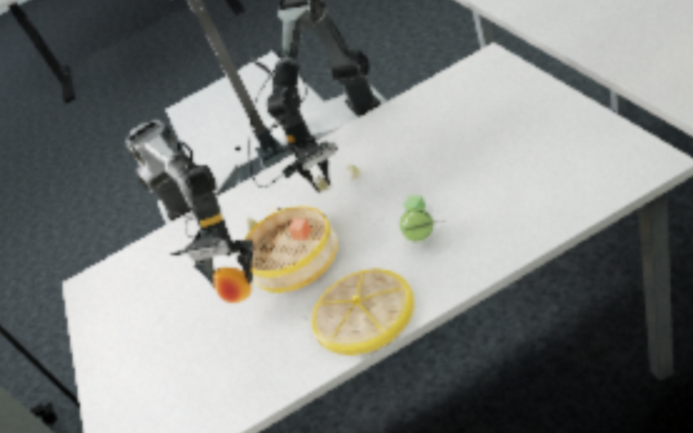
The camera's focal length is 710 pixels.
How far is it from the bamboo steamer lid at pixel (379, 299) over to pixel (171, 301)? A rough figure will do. About 0.6 m
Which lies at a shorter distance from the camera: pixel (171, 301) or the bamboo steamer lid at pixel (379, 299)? The bamboo steamer lid at pixel (379, 299)
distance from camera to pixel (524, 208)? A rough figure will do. About 1.5 m
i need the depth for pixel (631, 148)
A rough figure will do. About 1.6 m
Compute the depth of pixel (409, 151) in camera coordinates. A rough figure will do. About 1.8 m
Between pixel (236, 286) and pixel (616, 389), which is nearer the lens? Pixel (236, 286)
